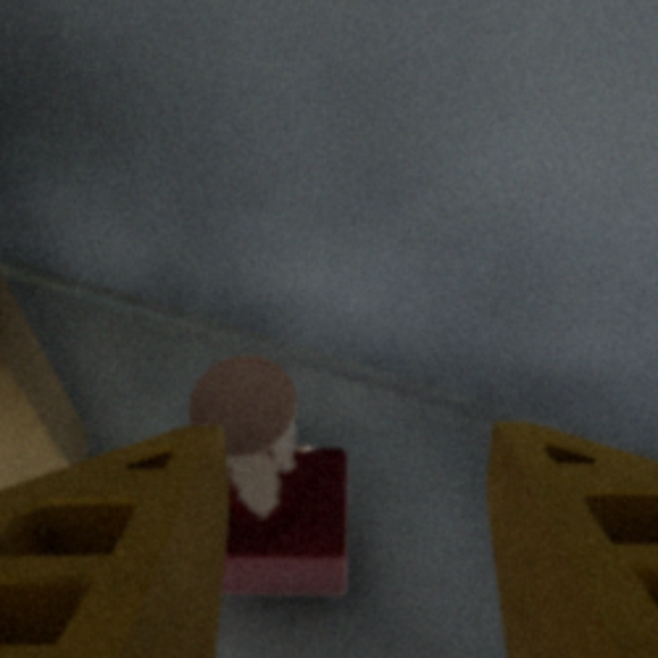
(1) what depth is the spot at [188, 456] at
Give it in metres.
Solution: about 0.08 metres
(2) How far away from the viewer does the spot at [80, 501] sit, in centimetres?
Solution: about 7 centimetres
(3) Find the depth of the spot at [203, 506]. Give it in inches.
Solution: about 3 inches
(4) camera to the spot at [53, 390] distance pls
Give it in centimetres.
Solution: about 16 centimetres
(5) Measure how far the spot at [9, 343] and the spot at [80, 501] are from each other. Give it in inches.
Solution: about 3 inches
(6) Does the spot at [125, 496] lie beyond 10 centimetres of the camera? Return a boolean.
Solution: false
